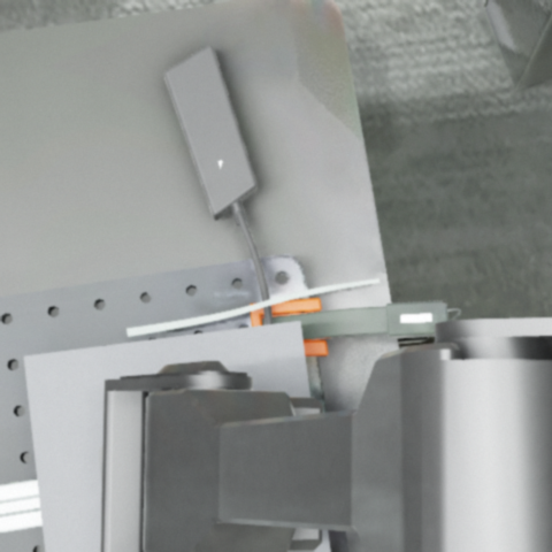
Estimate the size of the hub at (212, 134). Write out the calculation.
Actual size ≈ 8.6 cm
Edges: (187, 57), (235, 202)
Apparent size = sqrt((235 - 187)^2 + (202 - 57)^2) = 153 px
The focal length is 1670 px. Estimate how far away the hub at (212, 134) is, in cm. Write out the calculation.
Depth = focal length * actual size / apparent size = 1670 * 8.6 / 153 = 93.9 cm
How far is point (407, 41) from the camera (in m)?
1.754
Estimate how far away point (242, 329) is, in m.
0.844
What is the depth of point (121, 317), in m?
0.915
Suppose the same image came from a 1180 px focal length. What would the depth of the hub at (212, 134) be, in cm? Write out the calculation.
Depth = focal length * actual size / apparent size = 1180 * 8.6 / 153 = 66.3 cm
